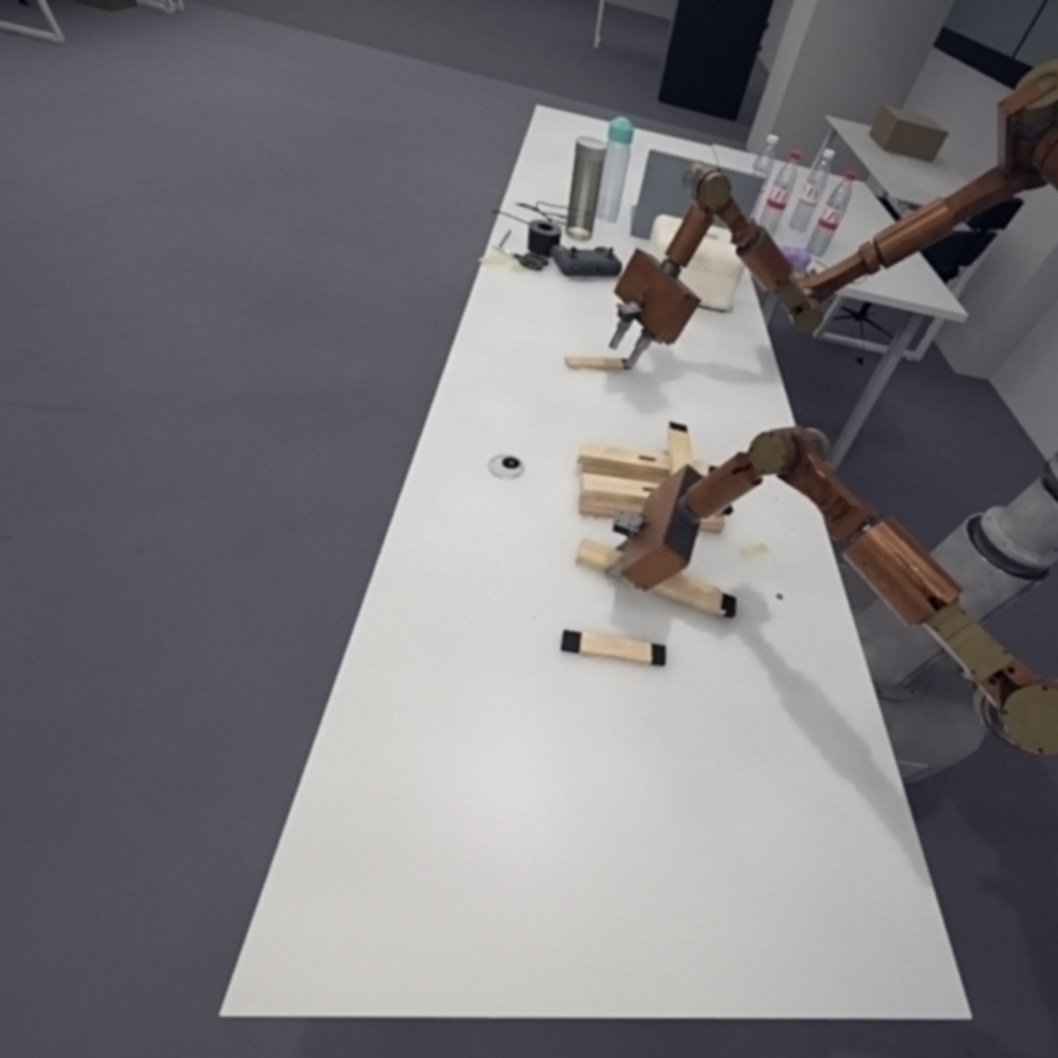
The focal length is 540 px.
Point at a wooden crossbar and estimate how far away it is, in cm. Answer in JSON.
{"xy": [591, 641], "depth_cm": 69.8}
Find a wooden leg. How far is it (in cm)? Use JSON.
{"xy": [693, 595], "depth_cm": 76.3}
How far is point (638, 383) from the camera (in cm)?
110.3
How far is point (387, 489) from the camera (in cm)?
178.2
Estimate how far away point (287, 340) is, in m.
2.16
